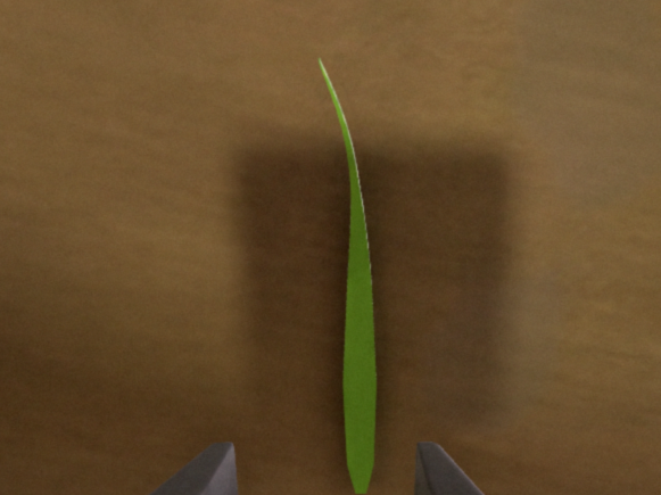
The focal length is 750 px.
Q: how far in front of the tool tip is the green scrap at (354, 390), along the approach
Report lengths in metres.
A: For the fingertips to be even with the green scrap at (354, 390), the arm must advance 0.023 metres.
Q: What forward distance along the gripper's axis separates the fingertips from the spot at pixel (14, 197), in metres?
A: Looking down the gripper's axis, the fingertips are behind the spot at pixel (14, 197) by 0.026 metres.
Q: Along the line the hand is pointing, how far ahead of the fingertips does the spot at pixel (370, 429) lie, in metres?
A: Moving straight along its axis, the tool tip reaches the level of the spot at pixel (370, 429) after 0.023 metres.
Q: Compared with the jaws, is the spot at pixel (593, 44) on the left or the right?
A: In this image, the spot at pixel (593, 44) sits on the gripper's right.
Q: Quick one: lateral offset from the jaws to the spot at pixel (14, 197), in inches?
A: The lateral shift required before the jaws line up with the spot at pixel (14, 197) is 2.0 inches left.
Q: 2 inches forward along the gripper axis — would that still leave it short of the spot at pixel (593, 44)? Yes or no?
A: No.
